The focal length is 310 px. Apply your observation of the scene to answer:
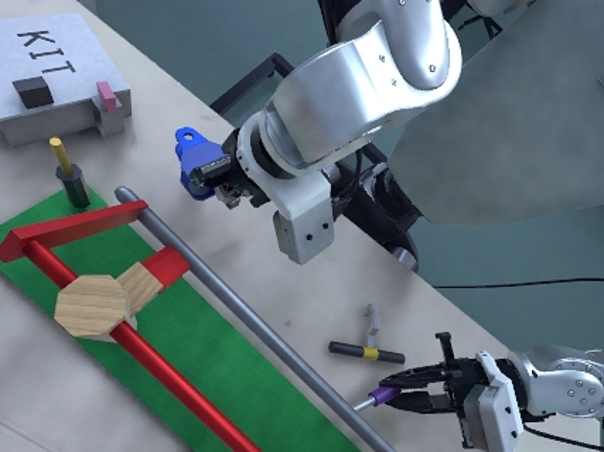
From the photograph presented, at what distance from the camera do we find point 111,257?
31.4 centimetres

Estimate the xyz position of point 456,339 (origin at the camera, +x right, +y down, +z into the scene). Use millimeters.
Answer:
(242, 180, 496)

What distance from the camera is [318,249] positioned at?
26.4 centimetres

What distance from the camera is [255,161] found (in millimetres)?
221

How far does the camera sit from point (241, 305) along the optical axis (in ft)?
0.696

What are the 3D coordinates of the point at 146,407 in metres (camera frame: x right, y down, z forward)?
(-0.151, 0.176, 0.295)

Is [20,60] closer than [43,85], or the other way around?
[43,85]

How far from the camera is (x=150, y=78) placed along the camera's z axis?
16.33 inches

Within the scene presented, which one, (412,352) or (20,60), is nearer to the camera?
(20,60)

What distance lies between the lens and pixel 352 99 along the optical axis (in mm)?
156

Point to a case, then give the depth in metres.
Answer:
[58,88], 0.309 metres

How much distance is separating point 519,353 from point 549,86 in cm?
26.3

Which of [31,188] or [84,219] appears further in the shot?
[31,188]

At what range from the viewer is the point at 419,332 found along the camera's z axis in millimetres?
469

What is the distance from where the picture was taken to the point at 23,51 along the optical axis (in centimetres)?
30.6

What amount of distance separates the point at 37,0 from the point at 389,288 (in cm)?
61.0

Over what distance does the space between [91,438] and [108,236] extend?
0.610ft

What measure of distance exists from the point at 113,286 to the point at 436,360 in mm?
471
